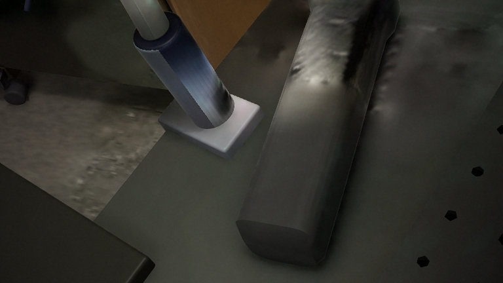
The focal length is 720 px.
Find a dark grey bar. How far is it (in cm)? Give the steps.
Pixel: (355, 38)
Endpoints: (275, 111), (358, 137)
Size in the image = sqrt((358 - 275)**2 + (137 - 111)**2) = 87 px
Actual size ~ 4.4 cm
Distance from the camera = focal length * actual size / size in the image = 720 * 4.4 / 87 = 36.4 cm
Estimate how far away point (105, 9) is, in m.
1.224
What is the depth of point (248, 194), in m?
0.338
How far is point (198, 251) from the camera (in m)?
0.368
